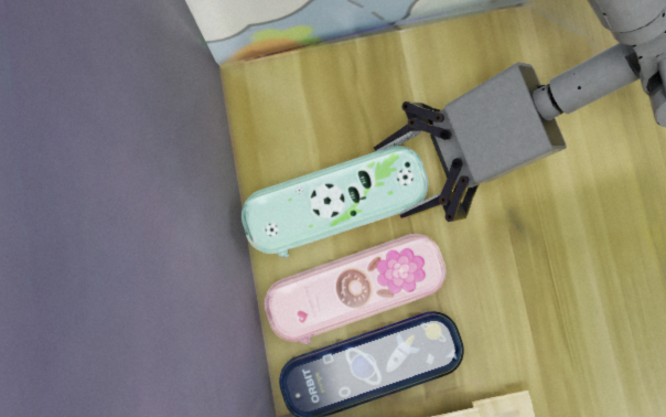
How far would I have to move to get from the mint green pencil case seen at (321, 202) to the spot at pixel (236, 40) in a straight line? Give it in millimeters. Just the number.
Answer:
238
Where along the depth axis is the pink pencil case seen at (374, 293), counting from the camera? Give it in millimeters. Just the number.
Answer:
907
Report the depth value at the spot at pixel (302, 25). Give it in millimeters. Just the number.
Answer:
961
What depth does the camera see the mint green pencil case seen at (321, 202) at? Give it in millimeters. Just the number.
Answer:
887
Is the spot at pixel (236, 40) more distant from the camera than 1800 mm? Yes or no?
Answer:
No
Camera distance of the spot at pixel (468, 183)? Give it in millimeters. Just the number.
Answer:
838
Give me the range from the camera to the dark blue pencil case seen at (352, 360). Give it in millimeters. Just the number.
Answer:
896
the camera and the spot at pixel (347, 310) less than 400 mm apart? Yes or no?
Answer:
No
